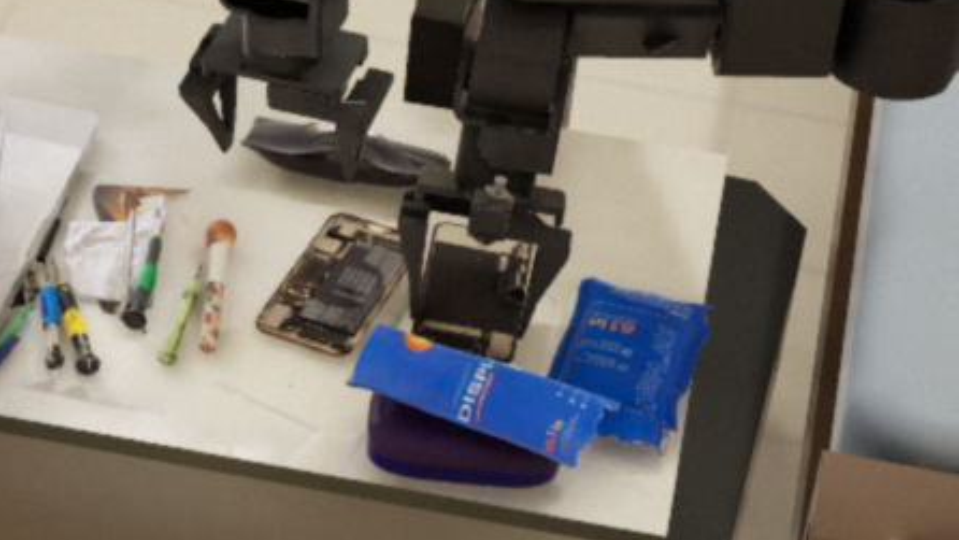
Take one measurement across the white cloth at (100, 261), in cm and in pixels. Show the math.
True size ≈ 4.3 cm
Opposite edges: (64, 261), (124, 261)
Apparent size = 124 − 64 = 60 px
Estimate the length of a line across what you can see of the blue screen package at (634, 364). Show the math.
True size ≈ 9.7 cm
Opposite edges: (561, 340), (689, 383)
Apparent size = √((689 − 561)² + (383 − 340)²) = 135 px
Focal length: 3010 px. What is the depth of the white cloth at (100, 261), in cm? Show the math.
Distance = focal length × true size ÷ apparent size = 3010 × 4.3 ÷ 60 = 215.7 cm
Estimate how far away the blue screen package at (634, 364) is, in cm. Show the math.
Distance = focal length × true size ÷ apparent size = 3010 × 9.7 ÷ 135 = 216.3 cm
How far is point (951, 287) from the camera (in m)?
2.643
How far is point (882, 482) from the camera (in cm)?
247.2
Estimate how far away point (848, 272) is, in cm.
293.9
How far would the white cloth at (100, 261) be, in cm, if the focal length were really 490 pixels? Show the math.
Distance = focal length × true size ÷ apparent size = 490 × 4.3 ÷ 60 = 35.1 cm
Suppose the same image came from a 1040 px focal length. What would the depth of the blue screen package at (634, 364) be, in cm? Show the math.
Distance = focal length × true size ÷ apparent size = 1040 × 9.7 ÷ 135 = 74.7 cm
